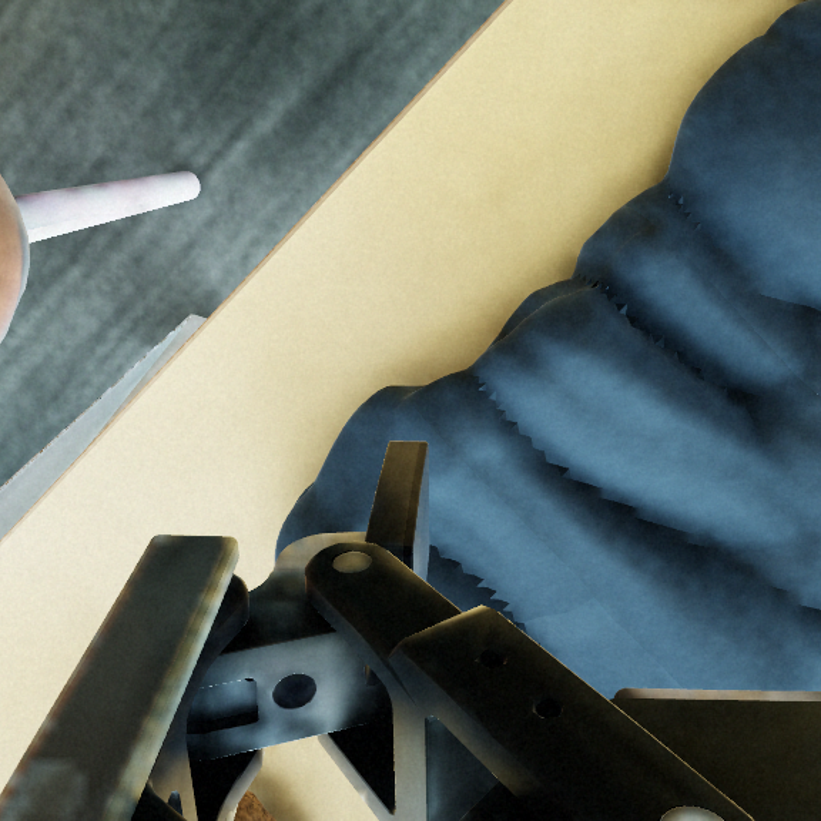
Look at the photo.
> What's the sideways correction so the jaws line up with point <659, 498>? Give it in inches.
right 0.4 in
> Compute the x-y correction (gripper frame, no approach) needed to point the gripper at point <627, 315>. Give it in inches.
right 0.1 in, up 0.6 in
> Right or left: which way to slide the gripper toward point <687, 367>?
right
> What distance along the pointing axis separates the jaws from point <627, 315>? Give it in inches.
2.0 in
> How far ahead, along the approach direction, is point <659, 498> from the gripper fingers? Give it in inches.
1.3 in
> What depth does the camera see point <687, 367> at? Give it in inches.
8.4 in
